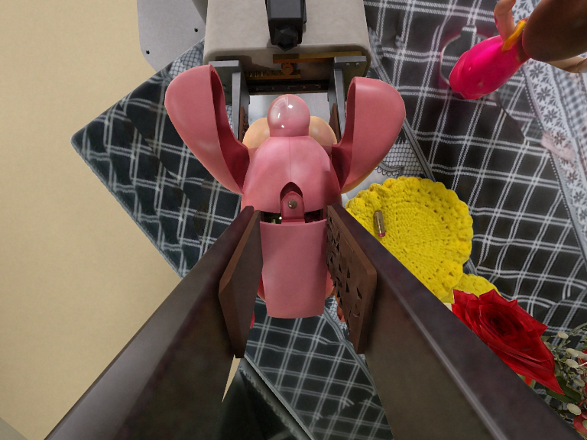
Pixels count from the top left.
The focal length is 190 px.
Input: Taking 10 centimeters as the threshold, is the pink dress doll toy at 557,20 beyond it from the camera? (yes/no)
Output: yes
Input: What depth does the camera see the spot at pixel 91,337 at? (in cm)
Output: 130.6 centimeters
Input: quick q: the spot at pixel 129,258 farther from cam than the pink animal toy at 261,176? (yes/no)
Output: yes
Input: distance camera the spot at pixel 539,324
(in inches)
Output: 9.1 inches
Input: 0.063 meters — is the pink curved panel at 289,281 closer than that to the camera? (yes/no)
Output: no
